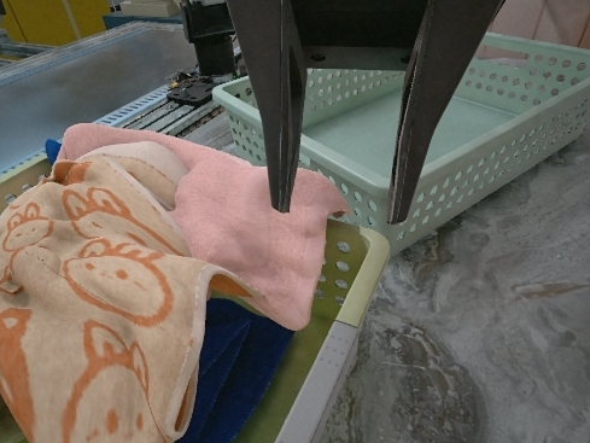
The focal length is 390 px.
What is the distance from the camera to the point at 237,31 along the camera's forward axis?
0.133 m

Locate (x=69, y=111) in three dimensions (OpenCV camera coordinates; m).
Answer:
(-0.362, -0.174, 0.611)

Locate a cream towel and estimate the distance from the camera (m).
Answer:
(133, 307), 0.147 m

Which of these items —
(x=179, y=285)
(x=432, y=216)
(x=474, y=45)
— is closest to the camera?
(x=474, y=45)

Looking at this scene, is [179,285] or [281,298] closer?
[179,285]

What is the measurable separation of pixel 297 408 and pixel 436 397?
0.122 m

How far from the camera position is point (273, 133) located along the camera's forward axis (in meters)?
0.140

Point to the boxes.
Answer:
(150, 4)

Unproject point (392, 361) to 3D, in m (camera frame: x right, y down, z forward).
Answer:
(0.062, 0.089, 0.247)

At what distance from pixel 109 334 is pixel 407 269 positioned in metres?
0.226

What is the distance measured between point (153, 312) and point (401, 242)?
215 mm

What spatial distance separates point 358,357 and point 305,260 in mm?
92

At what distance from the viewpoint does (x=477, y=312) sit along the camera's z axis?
0.898 feet

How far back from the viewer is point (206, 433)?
202mm

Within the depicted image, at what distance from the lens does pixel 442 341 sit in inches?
10.13

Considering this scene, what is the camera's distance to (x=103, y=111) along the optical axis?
602 millimetres

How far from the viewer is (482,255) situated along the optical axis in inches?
12.44

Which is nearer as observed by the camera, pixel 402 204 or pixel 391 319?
pixel 402 204

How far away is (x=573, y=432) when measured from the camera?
0.211 m
